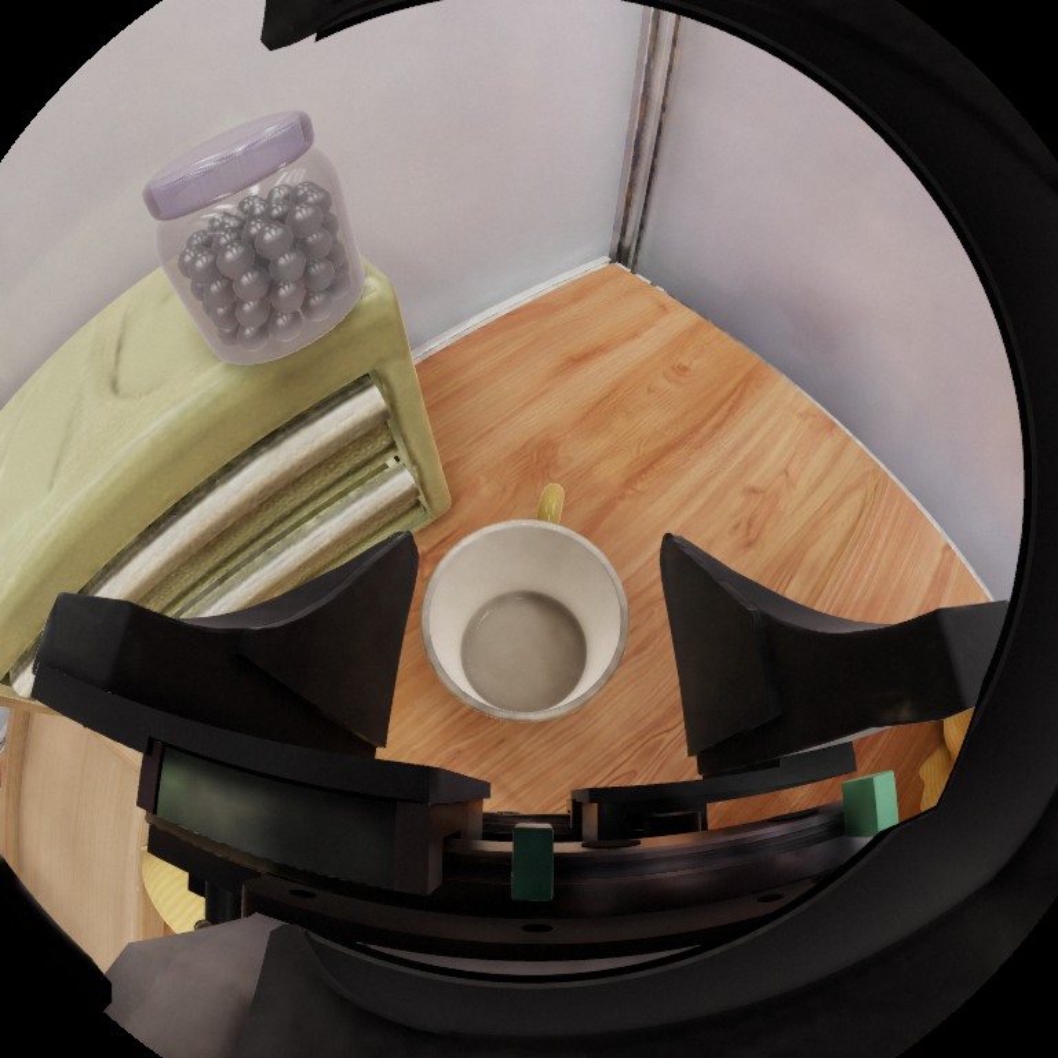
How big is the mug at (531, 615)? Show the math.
Actual size ≈ 7.8 cm
Opposite edges: (438, 677), (611, 564)
Apparent size = √((611 - 438)² + (677 - 564)²) = 207 px
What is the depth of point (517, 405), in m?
0.33
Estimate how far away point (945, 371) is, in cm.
25.5
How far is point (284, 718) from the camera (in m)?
0.07
